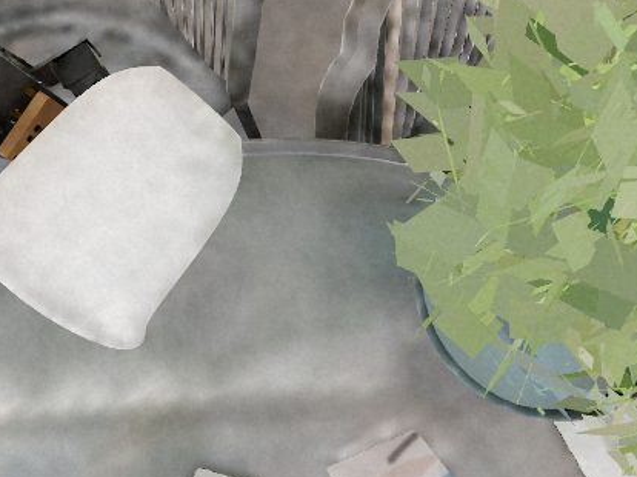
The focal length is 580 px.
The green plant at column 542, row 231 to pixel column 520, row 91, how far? ~6.1 centimeters
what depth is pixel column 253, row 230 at Around 42.0 centimeters.
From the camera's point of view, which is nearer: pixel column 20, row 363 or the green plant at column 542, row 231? The green plant at column 542, row 231 is nearer.
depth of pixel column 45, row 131 I'd say 22.3 centimeters.
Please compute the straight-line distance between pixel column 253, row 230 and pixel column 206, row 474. Approximately 16.6 centimeters.
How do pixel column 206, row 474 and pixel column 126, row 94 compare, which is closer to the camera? pixel column 126, row 94
